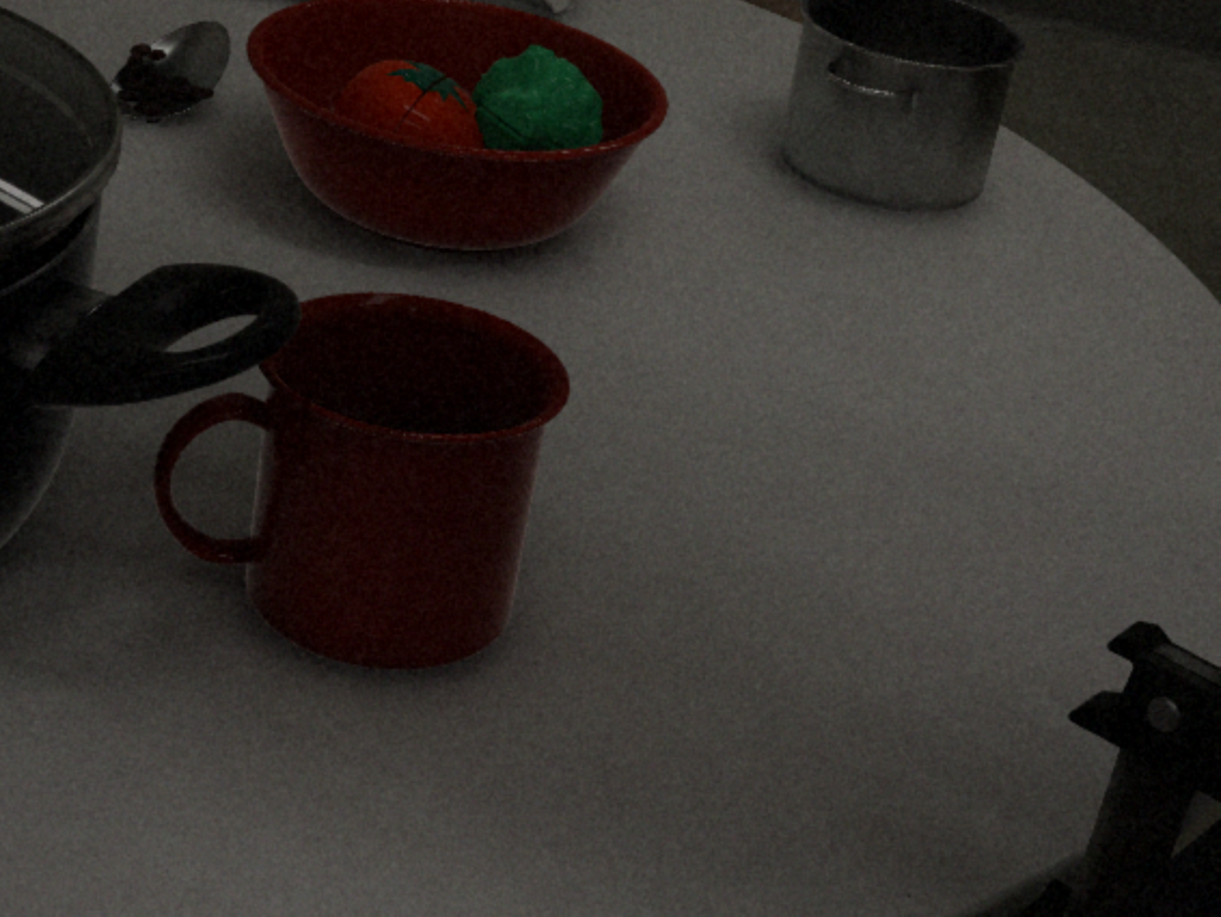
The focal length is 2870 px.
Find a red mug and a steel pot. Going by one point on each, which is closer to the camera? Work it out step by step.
Red mug: at (417, 423), depth ~ 87.1 cm
Steel pot: at (907, 130), depth ~ 117.1 cm
Compare the depths: 87.1 < 117.1
Closer to the camera: red mug
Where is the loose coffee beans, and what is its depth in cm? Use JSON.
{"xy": [152, 87], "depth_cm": 116.9}
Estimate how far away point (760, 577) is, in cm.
90.5
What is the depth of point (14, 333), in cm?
76.8
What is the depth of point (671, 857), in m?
0.766
